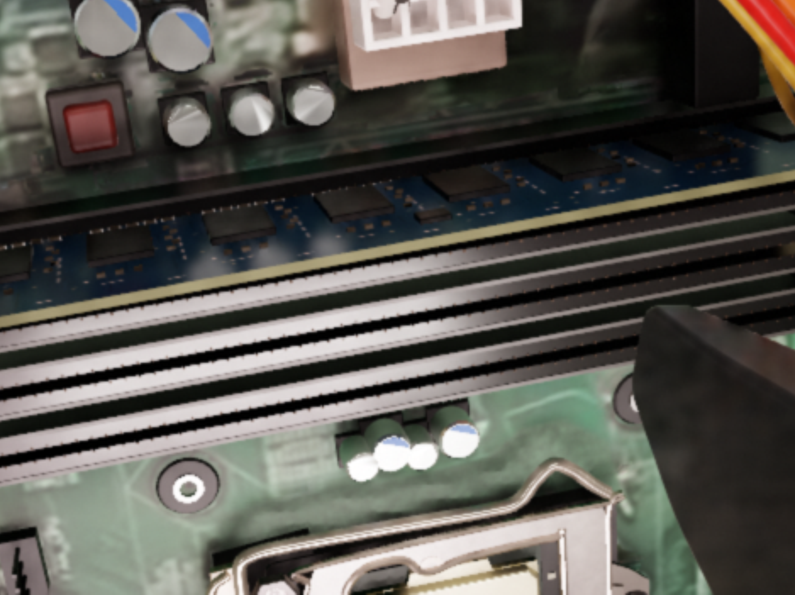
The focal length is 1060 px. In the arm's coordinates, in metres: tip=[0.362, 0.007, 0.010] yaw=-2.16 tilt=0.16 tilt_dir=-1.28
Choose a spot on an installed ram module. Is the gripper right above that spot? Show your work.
Installed ram module: pixel (636, 180)
Spot straight below the gripper: (253, 221)
Gap right in the image ≈ 0.045 m
Gap up in the image ≈ 0.012 m
Image right, in the arm's axes = (cos(yaw), sin(yaw)) = (cos(-2.16), sin(-2.16)) = (-0.556, -0.831)
Image up, in the arm's axes = (-sin(yaw), cos(yaw)) = (0.831, -0.556)
Move = gap right × image right + gap up × image up = 0.045 × (-0.556, -0.831) + 0.012 × (0.831, -0.556) = (-0.015, -0.044) m
Goal = tip + move = (0.362, 0.007) + (-0.015, -0.044) = (0.347, -0.037) m
Length of the move = √((-0.015)² + (-0.044)²) = 0.046 m
Lined up (within 0.02 m)? 0.046 ≥ 0.02, so no
